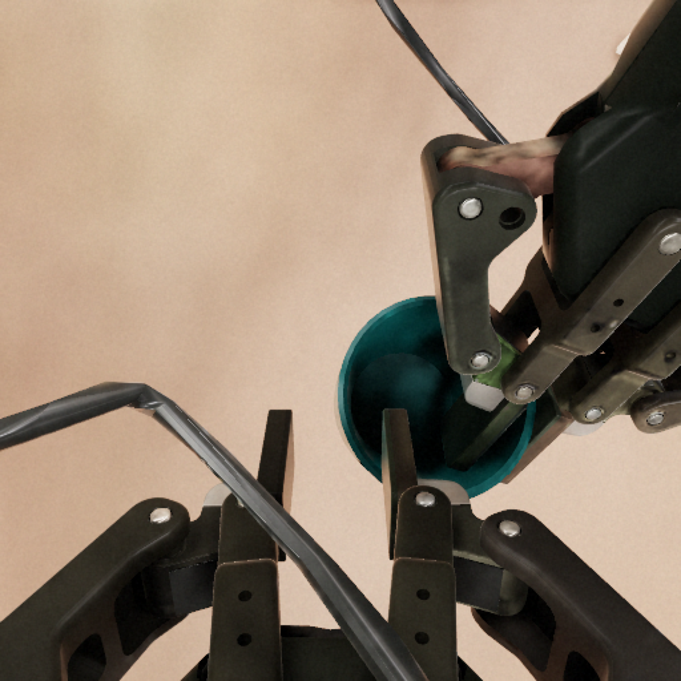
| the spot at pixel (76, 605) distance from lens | 115 millimeters |
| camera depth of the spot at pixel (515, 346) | 178 millimeters |
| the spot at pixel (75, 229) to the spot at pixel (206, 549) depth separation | 331 millimeters |
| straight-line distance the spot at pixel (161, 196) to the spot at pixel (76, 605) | 409 millimeters |
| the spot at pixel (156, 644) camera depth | 425 millimeters |
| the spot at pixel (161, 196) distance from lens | 482 millimeters |
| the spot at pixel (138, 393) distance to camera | 105 millimeters |
